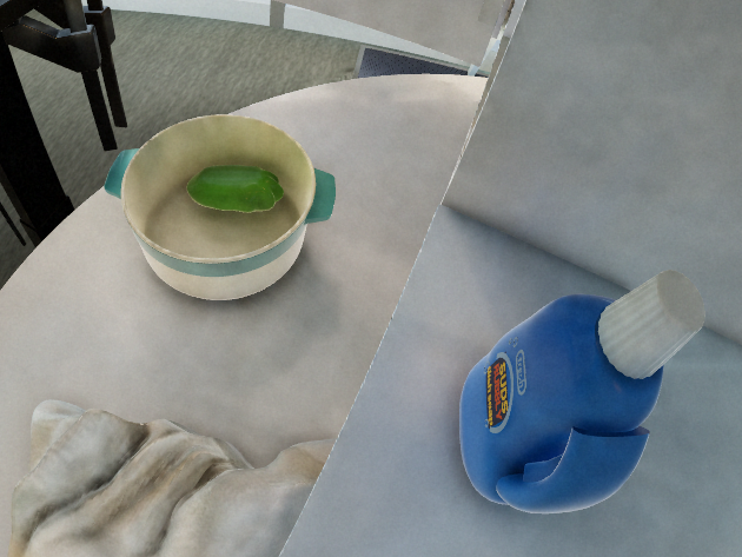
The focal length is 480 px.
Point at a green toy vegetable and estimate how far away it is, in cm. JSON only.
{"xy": [236, 183], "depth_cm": 33.1}
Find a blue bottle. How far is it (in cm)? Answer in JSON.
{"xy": [536, 385], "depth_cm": 13.8}
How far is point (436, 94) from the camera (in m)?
0.482
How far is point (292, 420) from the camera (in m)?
0.269
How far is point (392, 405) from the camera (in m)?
0.205
